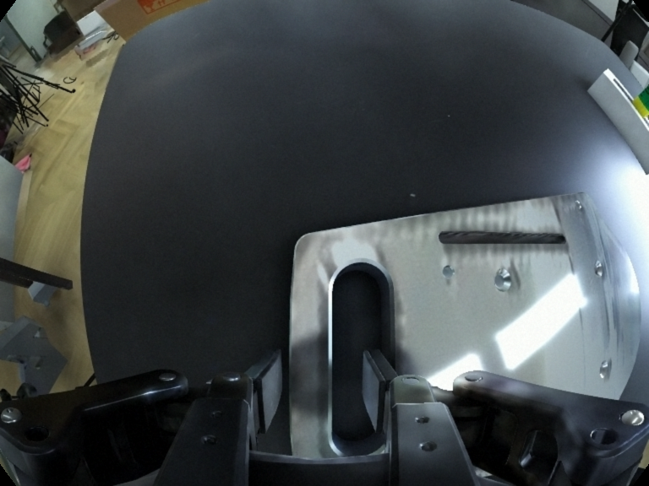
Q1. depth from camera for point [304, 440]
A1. Around 3.7 inches.

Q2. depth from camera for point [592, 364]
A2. Around 3.9 inches.

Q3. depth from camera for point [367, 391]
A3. Around 3.7 inches.

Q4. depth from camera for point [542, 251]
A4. Around 4.8 inches.

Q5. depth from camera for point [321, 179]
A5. Around 6.0 inches.

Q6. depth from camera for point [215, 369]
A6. Around 4.8 inches.

